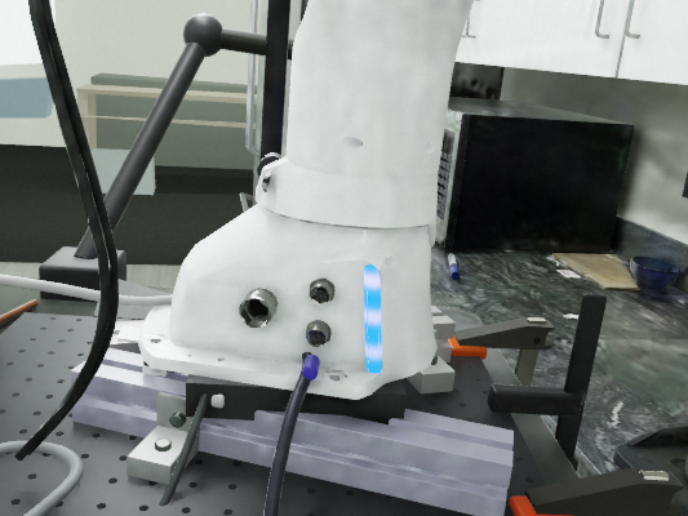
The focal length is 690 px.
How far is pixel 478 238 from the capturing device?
174.1 cm

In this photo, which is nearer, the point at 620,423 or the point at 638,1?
the point at 620,423

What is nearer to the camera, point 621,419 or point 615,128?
point 621,419

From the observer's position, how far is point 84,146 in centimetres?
35.0

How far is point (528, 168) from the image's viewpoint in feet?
5.609

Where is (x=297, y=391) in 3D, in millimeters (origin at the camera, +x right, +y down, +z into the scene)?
(-29, 83, 425)

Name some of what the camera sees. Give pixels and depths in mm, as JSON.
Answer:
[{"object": "blue bowl", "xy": [649, 279], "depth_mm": 1553}, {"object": "flat tan board", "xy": [611, 275], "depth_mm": 1632}]

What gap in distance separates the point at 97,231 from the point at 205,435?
0.179 meters

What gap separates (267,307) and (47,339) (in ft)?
0.948

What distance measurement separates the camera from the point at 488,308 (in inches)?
53.79

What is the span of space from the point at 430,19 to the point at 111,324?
0.257m

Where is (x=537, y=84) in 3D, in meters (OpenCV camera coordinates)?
(0.646, -0.579, 2.308)

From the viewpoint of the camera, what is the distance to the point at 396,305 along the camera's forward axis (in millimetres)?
466

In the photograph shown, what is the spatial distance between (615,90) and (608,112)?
0.061m

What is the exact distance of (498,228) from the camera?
1.744 m

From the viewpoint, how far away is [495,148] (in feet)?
5.503

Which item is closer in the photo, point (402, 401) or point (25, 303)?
point (402, 401)

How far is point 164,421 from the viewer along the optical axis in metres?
0.474
